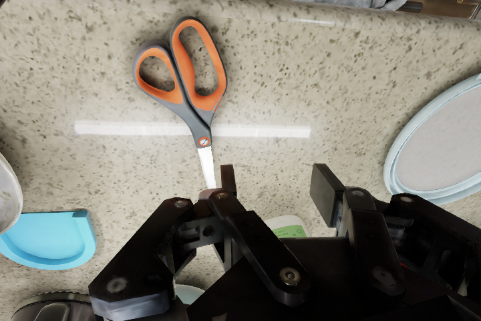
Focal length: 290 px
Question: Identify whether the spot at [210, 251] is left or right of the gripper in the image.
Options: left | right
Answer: left

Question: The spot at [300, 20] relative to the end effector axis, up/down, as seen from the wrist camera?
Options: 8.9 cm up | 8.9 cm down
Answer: 8.9 cm up

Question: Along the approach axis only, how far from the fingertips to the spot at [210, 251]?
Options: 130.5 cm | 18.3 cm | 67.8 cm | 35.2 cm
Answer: 18.3 cm

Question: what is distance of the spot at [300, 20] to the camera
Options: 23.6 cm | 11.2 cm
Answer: 23.6 cm

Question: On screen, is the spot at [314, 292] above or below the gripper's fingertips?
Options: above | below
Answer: below

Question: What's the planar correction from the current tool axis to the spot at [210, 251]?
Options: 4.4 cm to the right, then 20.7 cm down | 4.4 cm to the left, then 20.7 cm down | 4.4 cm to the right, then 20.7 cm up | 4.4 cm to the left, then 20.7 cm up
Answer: 4.4 cm to the left, then 20.7 cm down

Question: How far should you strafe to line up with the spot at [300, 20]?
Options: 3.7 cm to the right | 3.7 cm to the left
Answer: 3.7 cm to the right

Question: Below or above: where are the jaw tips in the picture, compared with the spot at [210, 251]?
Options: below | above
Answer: above

